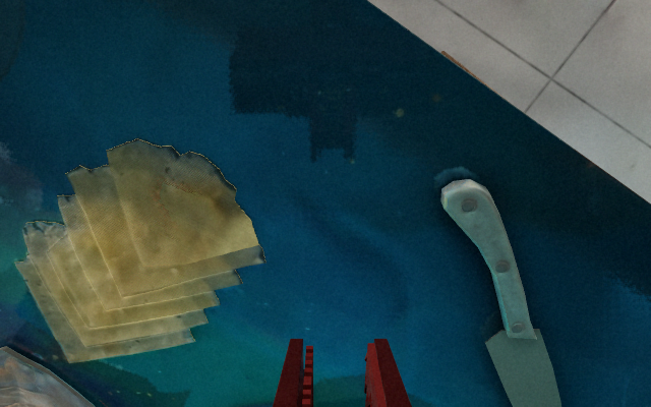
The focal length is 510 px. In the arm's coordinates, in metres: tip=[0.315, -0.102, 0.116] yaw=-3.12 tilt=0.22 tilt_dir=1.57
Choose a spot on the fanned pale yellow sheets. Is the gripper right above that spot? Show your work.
Fanned pale yellow sheets: at (173, 200)
Going straight down, the gripper lands at: (334, 217)
Error right in the image ≈ -0.076 m
Error up in the image ≈ 0.010 m
Image right, in the arm's axes = (cos(yaw), sin(yaw)) = (cos(-3.12), sin(-3.12)) = (-1.000, -0.022)
Image up, in the arm's axes = (-sin(yaw), cos(yaw)) = (0.022, -1.000)
Move = error right × image right + error up × image up = -0.076 × (-1.000, -0.022) + 0.010 × (0.022, -1.000) = (0.076, -0.008) m
New position = tip + move = (0.315, -0.102) + (0.076, -0.008) = (0.391, -0.110) m
Length of the move = √(0.076² + (-0.008)²) = 0.076 m
Lined up (within 0.02 m)? 0.076 ≥ 0.02, so no
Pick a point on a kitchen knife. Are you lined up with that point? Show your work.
Kitchen knife: at (533, 372)
Going straight down, the gripper lands at: (334, 217)
Error right in the image ≈ 0.107 m
Error up in the image ≈ -0.089 m
Image right, in the arm's axes = (cos(yaw), sin(yaw)) = (cos(-3.12), sin(-3.12)) = (-1.000, -0.022)
Image up, in the arm's axes = (-sin(yaw), cos(yaw)) = (0.022, -1.000)
Move = error right × image right + error up × image up = 0.107 × (-1.000, -0.022) + (-0.089) × (0.022, -1.000) = (-0.109, 0.087) m
New position = tip + move = (0.315, -0.102) + (-0.109, 0.087) = (0.206, -0.015) m
Length of the move = √((-0.109)² + 0.087²) = 0.139 m
Lined up (within 0.02 m)? 0.139 ≥ 0.02, so no
